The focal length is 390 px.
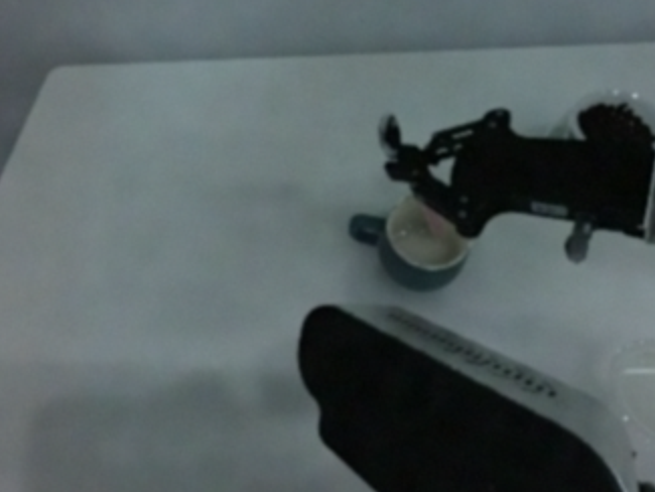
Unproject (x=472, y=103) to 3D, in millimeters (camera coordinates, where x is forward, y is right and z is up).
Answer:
(519, 191, 201)

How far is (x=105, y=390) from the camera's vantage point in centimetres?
43.4

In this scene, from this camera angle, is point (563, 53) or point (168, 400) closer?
point (168, 400)

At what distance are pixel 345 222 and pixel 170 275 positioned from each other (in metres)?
0.218

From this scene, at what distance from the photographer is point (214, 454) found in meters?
0.411

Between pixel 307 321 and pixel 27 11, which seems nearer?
pixel 307 321

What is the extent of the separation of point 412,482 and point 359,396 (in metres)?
0.026

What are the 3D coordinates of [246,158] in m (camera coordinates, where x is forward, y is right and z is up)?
(0.514, -0.114, 0.127)

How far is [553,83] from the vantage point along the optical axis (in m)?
0.521

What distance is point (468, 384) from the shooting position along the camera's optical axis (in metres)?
0.109

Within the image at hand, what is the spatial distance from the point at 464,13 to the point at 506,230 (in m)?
0.306

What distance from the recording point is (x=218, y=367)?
435mm

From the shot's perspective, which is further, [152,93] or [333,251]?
[152,93]

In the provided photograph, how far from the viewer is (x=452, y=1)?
49.2cm

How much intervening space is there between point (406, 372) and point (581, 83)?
0.568m

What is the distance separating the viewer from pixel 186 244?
1.576 ft

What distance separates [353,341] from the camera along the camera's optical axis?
0.447 feet
